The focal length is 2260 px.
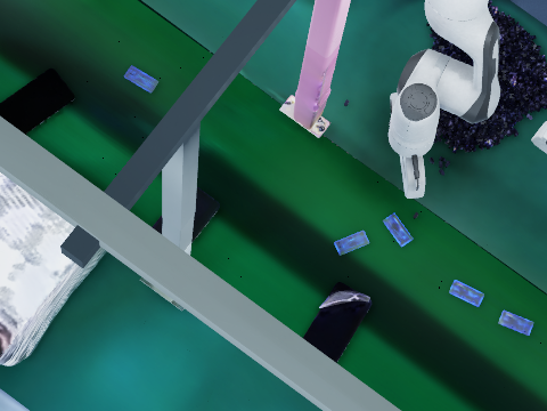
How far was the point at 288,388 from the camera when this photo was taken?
430.3 cm

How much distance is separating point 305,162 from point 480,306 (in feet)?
1.454

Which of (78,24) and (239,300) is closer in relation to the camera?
(239,300)

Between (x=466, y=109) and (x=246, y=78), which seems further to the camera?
(x=246, y=78)

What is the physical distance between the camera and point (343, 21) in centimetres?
393.9

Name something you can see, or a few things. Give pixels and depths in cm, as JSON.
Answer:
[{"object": "black rectangular slab", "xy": [332, 343], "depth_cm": 433.7}, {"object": "pink post", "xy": [300, 110], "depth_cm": 437.9}]

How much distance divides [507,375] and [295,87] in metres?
0.705

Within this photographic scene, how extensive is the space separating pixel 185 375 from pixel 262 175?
0.429 metres

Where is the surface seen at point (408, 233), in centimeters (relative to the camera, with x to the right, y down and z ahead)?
(26.4, 5.5, 441.2)

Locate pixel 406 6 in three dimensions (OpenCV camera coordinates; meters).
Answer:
(0.267, -0.400, 4.540)

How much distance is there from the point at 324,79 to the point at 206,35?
40.8 cm

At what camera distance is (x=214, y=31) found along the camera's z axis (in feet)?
14.774

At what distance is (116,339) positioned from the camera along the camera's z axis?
4311mm

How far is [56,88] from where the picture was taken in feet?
14.588

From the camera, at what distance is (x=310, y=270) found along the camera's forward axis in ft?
14.382

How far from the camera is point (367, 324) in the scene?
4360mm

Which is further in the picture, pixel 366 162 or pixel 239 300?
pixel 366 162

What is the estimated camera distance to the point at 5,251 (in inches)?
165.03
